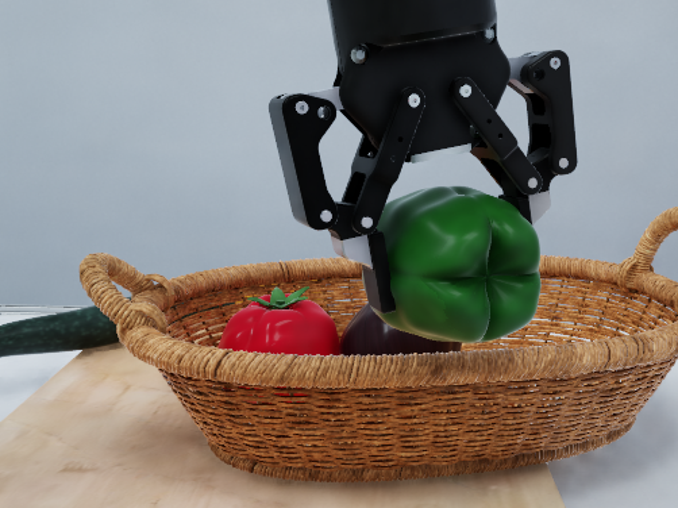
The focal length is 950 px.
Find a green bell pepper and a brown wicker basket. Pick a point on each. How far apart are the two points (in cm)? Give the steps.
Green bell pepper: pixel (462, 251), depth ≈ 40.5 cm
Brown wicker basket: pixel (515, 434), depth ≈ 53.7 cm
Offset across the image ≈ 11.2 cm
Depth offset = 53.7 − 40.5 = 13.2 cm
Straight-line distance = √(offset across the image² + depth offset²) = √(11.2² + 13.2²) = 17.3 cm
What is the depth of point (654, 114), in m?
1.100
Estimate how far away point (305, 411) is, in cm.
50.5
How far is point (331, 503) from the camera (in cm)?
51.2
